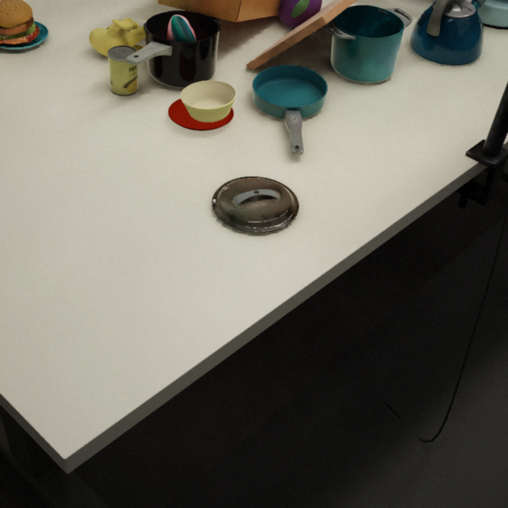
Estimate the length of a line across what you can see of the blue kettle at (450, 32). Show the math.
Actual span ≈ 12.0 cm
Edge pixels: (410, 32), (484, 32)
Apparent span = 484 - 410 = 74 px
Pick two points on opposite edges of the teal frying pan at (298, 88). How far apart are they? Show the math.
Actual span ≈ 9.4 cm
Edge pixels: (252, 90), (310, 115)
Apparent span = √((310 - 252)² + (115 - 90)²) = 63 px
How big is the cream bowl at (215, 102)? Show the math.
Actual span ≈ 7.5 cm
Edge pixels: (182, 101), (233, 101)
Apparent span = 233 - 182 = 51 px
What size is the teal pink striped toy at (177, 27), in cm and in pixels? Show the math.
Actual span ≈ 3.7 cm
Edge pixels: (168, 27), (193, 29)
Apparent span = √((193 - 168)² + (29 - 27)²) = 25 px
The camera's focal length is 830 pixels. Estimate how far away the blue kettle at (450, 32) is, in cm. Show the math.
Distance = focal length · actual span / apparent span = 830 · 12.0 / 74 = 134.6 cm
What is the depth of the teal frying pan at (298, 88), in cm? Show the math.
Distance = focal length · actual span / apparent span = 830 · 9.4 / 63 = 123.8 cm
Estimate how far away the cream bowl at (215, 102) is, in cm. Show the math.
Distance = focal length · actual span / apparent span = 830 · 7.5 / 51 = 122.1 cm
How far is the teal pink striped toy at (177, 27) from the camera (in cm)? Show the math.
Distance = focal length · actual span / apparent span = 830 · 3.7 / 25 = 122.8 cm
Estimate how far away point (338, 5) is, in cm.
124.2
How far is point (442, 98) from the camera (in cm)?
131.1
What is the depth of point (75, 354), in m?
0.893
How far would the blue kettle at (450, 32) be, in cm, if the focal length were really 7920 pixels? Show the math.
Distance = focal length · actual span / apparent span = 7920 · 12.0 / 74 = 1284.3 cm
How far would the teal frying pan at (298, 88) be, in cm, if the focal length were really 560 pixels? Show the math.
Distance = focal length · actual span / apparent span = 560 · 9.4 / 63 = 83.6 cm
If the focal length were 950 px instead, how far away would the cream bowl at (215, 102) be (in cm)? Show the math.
Distance = focal length · actual span / apparent span = 950 · 7.5 / 51 = 139.7 cm
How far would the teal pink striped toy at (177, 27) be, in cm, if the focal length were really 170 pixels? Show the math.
Distance = focal length · actual span / apparent span = 170 · 3.7 / 25 = 25.2 cm
